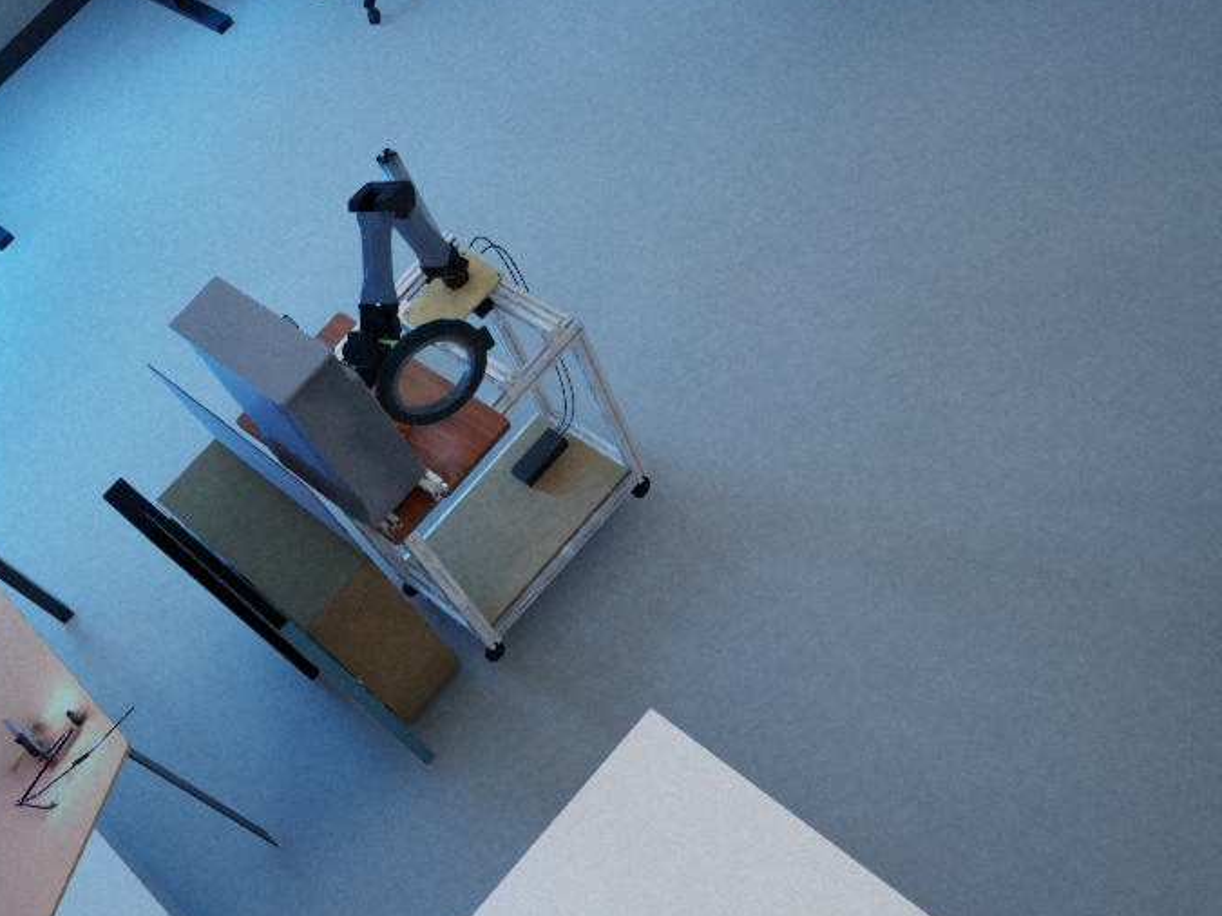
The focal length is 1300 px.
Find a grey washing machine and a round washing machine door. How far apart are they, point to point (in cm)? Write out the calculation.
Grey washing machine: at (352, 438), depth ~ 255.4 cm
Round washing machine door: at (424, 393), depth ~ 267.5 cm
Offset in the image plane ~ 17.2 cm
Depth offset = 267.5 - 255.4 = 12.1 cm
Distance = sqrt(offset in the image plane**2 + depth offset**2) = sqrt(17.2**2 + 12.1**2) = 21.0 cm
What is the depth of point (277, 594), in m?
3.001
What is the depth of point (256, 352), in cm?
245.4
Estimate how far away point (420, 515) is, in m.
2.780
